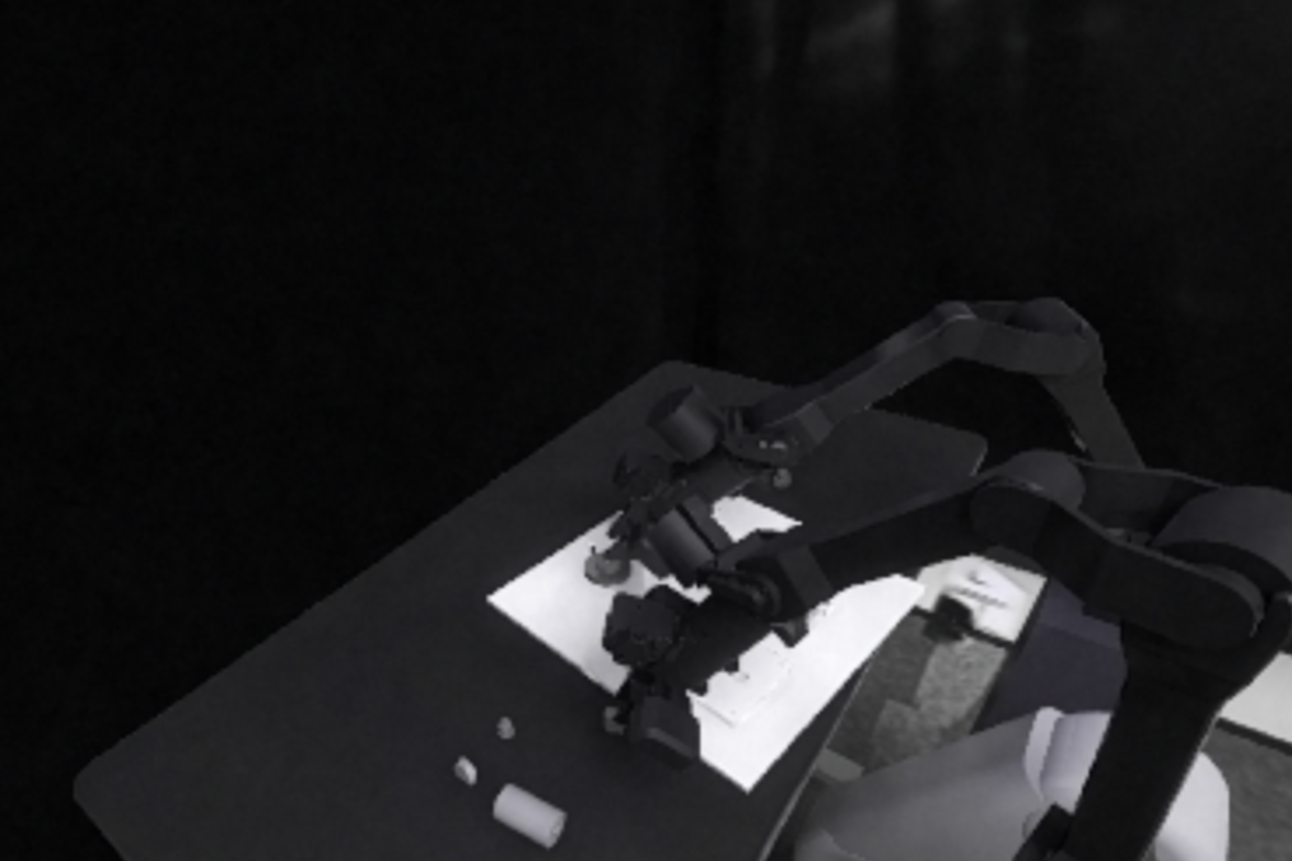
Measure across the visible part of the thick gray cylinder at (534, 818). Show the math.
Real size ≈ 6.3 cm
Edge pixels: (497, 798), (559, 832)
Size in pixels = sqrt((559 - 497)^2 + (832 - 798)^2) = 71 px
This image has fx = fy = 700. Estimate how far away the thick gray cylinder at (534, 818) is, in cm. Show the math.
Depth = focal length * real size / size in pixels = 700 * 6.3 / 71 = 62.1 cm
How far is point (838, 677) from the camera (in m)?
0.75
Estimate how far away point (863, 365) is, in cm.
68.9
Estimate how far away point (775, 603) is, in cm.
50.2
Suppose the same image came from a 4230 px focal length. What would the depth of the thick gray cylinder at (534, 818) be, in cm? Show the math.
Depth = focal length * real size / size in pixels = 4230 * 6.3 / 71 = 375.3 cm
